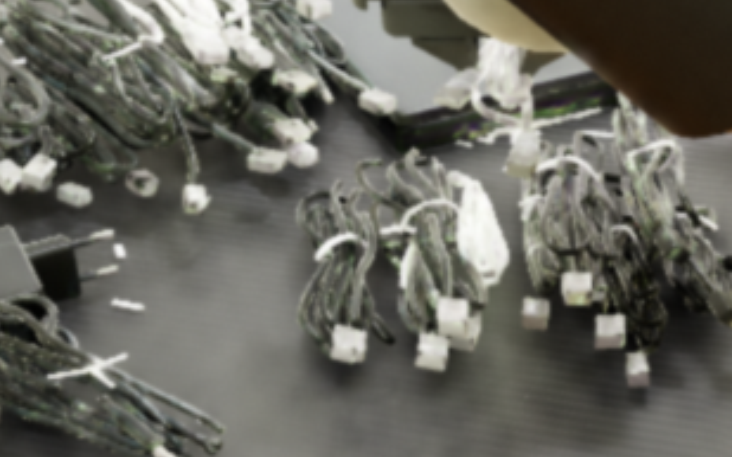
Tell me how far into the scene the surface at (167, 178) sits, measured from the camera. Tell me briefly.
111 cm, roughly.

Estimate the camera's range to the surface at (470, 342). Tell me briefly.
Depth: 96 cm.

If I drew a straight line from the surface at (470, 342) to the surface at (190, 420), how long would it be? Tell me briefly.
Approximately 10 cm.

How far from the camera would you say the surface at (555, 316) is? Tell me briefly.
Its depth is about 101 cm.

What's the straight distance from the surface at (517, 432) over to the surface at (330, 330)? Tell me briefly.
About 8 cm, straight-line.

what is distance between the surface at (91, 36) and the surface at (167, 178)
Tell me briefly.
That's roughly 7 cm.

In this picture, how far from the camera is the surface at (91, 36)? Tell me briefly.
It's 107 cm away.

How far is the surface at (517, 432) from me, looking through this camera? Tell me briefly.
Maybe 95 cm.

